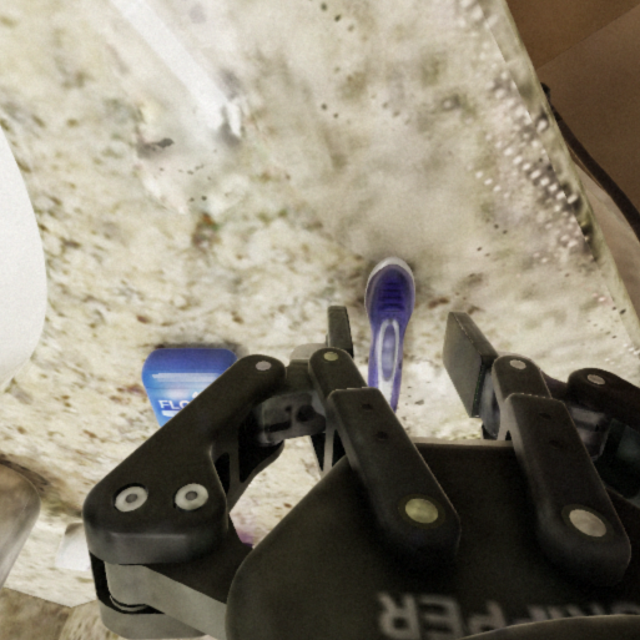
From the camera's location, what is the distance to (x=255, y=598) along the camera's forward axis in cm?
6.6

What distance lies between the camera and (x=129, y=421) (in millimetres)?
243

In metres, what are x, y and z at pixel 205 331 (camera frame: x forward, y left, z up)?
(0.193, 0.050, -0.003)

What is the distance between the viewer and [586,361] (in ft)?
0.666

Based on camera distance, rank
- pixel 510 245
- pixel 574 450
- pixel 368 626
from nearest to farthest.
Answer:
pixel 368 626, pixel 574 450, pixel 510 245

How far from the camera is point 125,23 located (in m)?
0.111

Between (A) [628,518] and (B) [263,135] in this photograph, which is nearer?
(A) [628,518]

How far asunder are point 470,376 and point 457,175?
0.065m

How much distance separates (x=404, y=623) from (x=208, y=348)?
148 millimetres

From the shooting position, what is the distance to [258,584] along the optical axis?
6.8cm

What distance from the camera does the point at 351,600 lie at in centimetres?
6.6

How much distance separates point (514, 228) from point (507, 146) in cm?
3.2

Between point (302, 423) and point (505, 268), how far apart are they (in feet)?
0.326

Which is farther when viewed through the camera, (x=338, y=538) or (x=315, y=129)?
(x=315, y=129)

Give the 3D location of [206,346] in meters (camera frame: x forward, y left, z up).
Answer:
(0.200, 0.051, -0.010)

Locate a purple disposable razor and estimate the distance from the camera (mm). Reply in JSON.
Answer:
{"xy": [388, 323], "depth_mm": 170}

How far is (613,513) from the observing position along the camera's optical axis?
0.073 metres

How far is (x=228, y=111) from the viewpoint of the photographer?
0.416 ft
